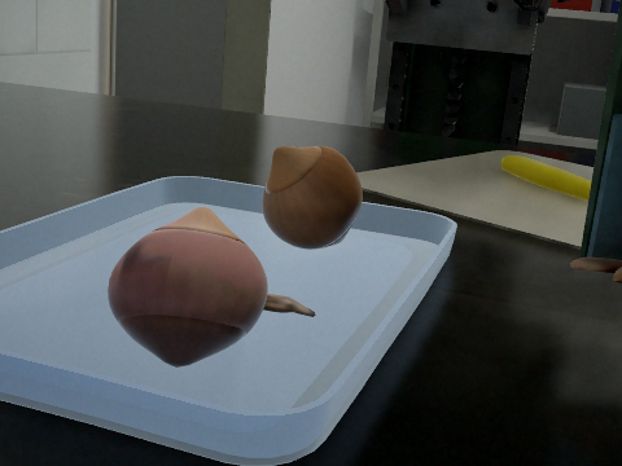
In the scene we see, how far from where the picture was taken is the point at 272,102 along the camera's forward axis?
2.127 m

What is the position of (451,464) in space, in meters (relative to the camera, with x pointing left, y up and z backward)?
(-0.030, -0.050, -0.172)

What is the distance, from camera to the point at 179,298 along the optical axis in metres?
0.180

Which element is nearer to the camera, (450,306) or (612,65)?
(612,65)

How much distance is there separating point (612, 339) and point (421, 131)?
0.632 metres

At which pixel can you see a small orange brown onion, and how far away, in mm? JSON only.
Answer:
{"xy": [310, 193], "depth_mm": 279}

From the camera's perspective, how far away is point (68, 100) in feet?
2.204

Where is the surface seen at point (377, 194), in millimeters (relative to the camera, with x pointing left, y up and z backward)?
(-35, 20, -423)

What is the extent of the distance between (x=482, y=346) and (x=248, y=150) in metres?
0.306

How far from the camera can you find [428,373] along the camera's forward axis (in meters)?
0.215

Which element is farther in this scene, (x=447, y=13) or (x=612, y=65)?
(x=447, y=13)

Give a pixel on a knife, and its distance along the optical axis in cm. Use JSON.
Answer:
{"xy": [543, 176], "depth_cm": 45.8}

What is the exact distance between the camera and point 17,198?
353 mm

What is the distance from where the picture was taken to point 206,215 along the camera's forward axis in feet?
0.650

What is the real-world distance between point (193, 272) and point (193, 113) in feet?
1.633

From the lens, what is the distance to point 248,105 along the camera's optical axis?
2.074m

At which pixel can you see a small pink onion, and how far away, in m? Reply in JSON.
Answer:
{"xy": [188, 284], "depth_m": 0.180}

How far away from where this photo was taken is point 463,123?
0.851 metres

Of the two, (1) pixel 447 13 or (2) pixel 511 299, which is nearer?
(2) pixel 511 299

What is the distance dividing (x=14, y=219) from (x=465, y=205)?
0.690ft
